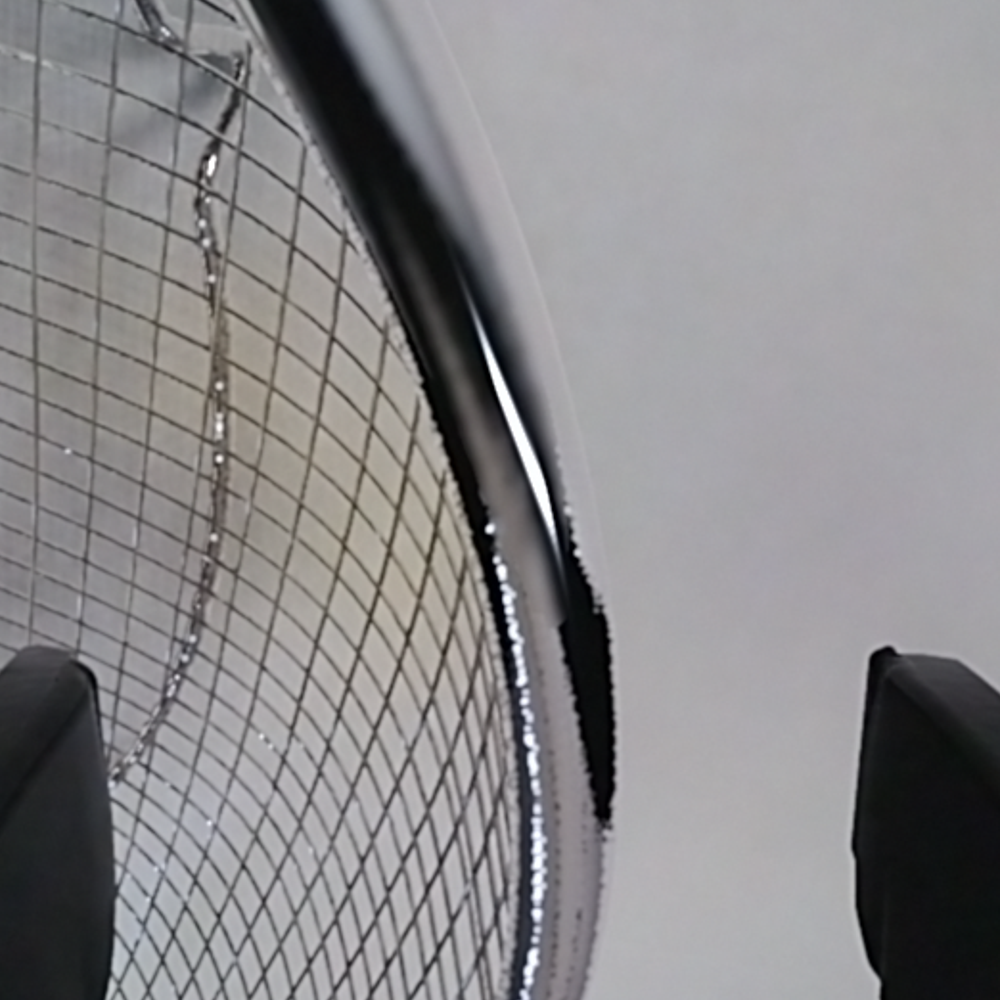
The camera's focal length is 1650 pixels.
How far must the end effector move forward until its tips are level with the surface at <738, 0>?

36 mm.

Within 30 mm, is the end effector aimed at the surface at <738, 0>? Yes or no?

No.

